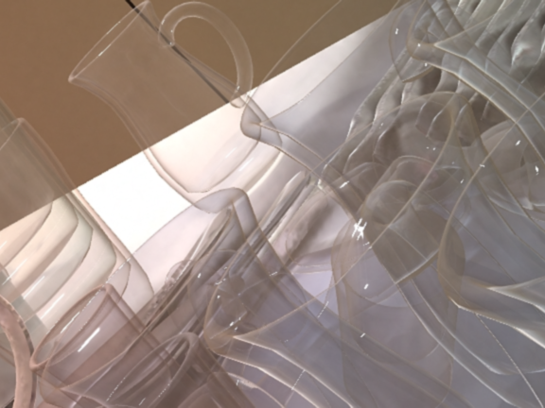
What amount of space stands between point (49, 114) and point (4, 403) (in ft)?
4.648

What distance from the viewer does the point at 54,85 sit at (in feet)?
6.784

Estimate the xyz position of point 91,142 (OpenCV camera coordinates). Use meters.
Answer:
(-0.252, -0.086, 2.078)

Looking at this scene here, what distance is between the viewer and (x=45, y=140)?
204.2cm

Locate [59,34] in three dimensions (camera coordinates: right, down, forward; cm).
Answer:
(-29.9, -23.8, 208.9)

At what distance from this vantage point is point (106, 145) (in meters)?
2.089

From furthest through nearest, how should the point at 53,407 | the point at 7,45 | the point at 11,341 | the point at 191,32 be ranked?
the point at 191,32 > the point at 7,45 > the point at 53,407 > the point at 11,341

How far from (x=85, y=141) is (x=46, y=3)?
0.203 meters

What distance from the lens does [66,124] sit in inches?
81.27

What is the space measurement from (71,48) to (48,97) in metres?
0.084

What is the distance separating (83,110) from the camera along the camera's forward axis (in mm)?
2083

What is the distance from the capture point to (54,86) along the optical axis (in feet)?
6.783

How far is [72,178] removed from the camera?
205.0 centimetres

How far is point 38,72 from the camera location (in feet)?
6.756

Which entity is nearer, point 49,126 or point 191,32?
point 49,126

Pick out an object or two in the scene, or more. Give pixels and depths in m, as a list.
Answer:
- small glass jug (199, 111): 0.620 m

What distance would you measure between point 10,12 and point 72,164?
0.227 metres

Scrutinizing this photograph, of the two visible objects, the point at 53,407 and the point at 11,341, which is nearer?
the point at 11,341
